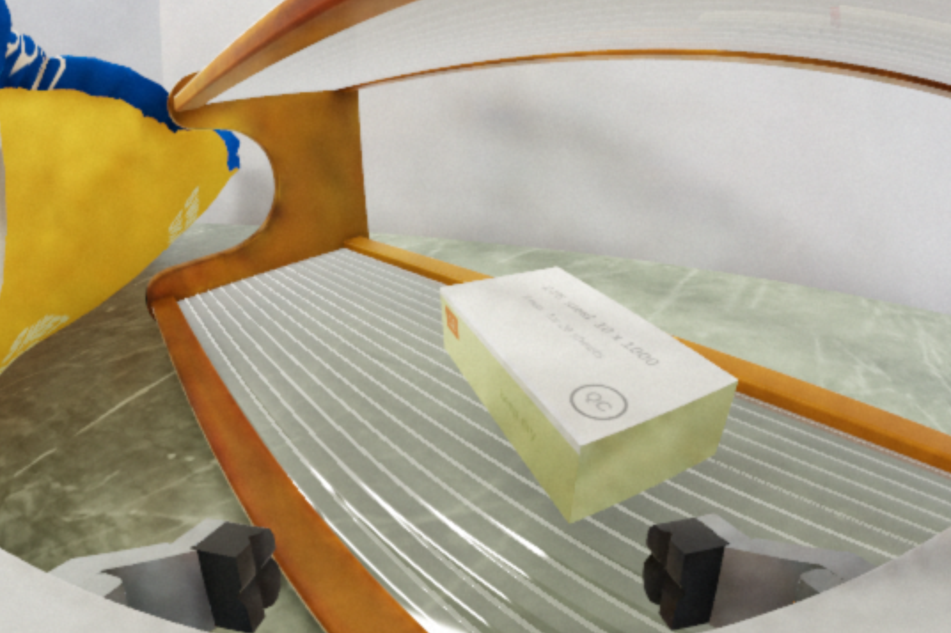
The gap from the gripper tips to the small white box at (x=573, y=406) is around 5 cm.
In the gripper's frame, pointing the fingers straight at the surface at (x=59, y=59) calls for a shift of 20 cm to the left and 18 cm up.
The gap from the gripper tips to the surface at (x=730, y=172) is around 37 cm.
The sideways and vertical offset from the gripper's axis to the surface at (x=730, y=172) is 22 cm to the right and 18 cm up.
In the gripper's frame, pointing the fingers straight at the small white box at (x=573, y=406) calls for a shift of 3 cm to the right and 3 cm up.
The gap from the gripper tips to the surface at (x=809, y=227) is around 39 cm.
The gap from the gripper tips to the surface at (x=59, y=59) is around 28 cm.
